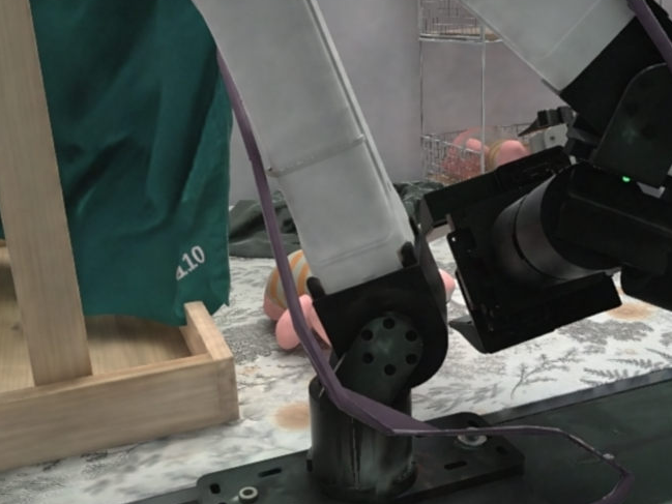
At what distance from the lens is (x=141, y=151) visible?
2.333ft

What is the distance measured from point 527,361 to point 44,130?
430mm

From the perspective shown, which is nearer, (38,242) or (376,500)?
(376,500)

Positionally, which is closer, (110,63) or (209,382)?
(209,382)

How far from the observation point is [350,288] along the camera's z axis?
412mm

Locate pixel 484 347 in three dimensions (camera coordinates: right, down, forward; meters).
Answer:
(0.096, 0.062, 0.506)

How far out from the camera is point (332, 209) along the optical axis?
407 millimetres

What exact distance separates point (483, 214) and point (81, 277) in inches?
15.51

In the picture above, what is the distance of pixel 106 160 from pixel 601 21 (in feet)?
1.647

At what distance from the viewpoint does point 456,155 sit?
3.936ft

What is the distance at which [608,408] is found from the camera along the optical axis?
0.595 m

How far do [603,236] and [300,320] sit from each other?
162 millimetres

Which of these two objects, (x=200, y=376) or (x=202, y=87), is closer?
(x=200, y=376)

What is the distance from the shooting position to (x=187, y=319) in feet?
2.184

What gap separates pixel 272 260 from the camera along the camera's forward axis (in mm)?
949

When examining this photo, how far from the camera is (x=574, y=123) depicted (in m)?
0.436

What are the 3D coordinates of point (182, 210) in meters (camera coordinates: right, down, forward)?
(-0.139, -0.038, 0.697)

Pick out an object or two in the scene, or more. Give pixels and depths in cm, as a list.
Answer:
- wooden clothes rack [6,335]: 73.2 cm
